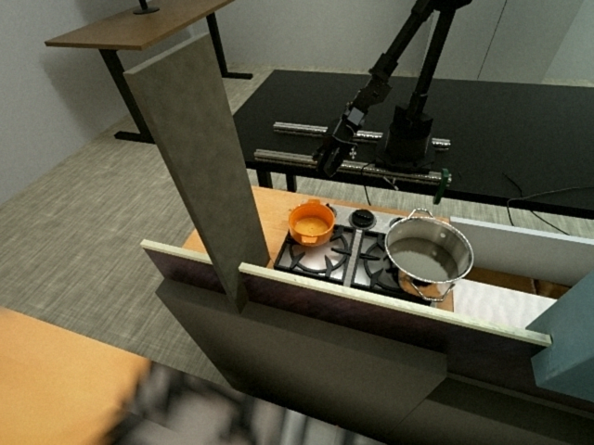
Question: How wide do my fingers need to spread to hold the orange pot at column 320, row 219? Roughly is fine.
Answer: 9 cm

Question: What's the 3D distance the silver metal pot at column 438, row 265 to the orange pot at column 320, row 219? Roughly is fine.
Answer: 24 cm

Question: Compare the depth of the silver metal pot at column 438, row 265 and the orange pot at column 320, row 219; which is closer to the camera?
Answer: the silver metal pot

